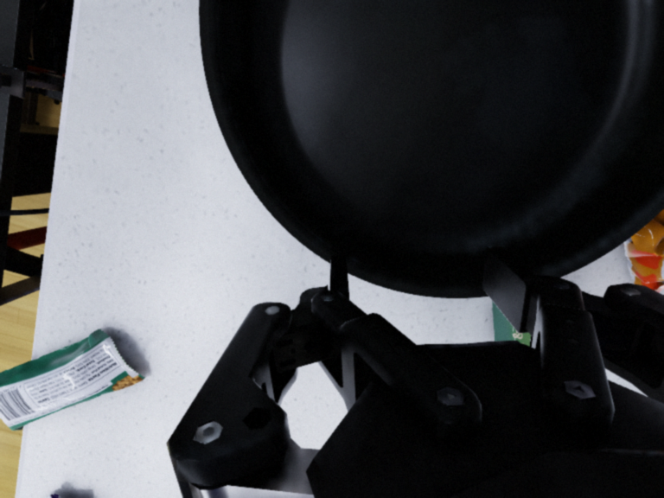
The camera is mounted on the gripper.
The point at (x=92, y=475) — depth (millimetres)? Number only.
324
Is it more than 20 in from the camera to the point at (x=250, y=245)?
No.
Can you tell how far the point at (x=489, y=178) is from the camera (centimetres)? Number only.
25.3
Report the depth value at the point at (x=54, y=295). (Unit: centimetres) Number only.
28.3
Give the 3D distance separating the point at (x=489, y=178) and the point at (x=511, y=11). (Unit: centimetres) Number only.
10.3
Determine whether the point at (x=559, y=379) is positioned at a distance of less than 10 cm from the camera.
Yes.
